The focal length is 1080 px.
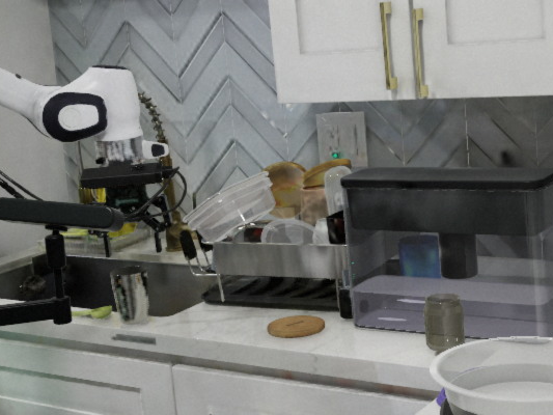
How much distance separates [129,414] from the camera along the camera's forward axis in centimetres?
204.4

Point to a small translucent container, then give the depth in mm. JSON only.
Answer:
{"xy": [447, 325], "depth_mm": 1674}

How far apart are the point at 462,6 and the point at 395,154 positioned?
0.55 metres

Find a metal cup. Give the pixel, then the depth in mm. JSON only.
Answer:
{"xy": [133, 301], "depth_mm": 1980}

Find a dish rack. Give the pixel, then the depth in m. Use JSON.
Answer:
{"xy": [278, 266], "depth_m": 1.972}

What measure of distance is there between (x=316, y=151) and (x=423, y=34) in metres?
0.62

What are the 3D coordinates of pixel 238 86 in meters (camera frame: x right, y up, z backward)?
(-0.089, 0.280, -2.509)

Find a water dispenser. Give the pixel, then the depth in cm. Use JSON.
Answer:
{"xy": [520, 174], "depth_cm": 168.4}

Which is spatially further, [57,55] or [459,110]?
[57,55]

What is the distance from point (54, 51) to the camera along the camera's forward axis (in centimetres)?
282.5

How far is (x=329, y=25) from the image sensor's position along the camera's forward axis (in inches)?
76.95

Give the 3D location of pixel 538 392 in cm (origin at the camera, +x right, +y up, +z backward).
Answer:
(19.3, -13.6, -80.0)

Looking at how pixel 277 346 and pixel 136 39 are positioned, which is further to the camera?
pixel 136 39

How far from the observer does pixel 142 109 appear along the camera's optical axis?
8.829ft

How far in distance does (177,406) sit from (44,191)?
1058 millimetres

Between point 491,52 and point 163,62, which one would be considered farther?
point 163,62

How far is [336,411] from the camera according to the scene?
5.738ft

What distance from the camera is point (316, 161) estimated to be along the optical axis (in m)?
2.43

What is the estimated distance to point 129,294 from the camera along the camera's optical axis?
1.98m

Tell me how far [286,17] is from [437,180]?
479 mm

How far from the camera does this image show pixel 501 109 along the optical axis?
2.15 meters
